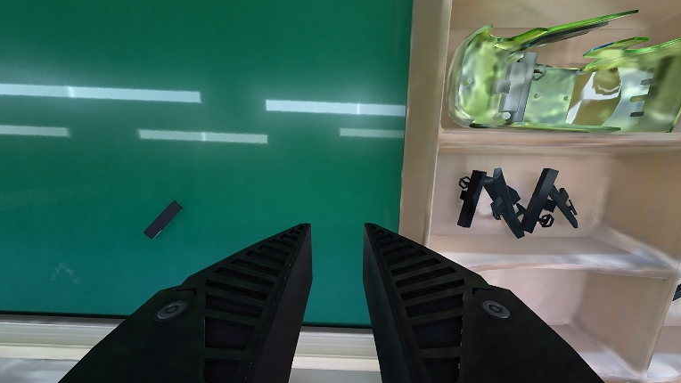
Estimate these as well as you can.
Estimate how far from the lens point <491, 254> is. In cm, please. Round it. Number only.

14

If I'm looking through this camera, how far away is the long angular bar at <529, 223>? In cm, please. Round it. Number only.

15

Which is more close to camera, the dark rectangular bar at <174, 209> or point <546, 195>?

point <546, 195>

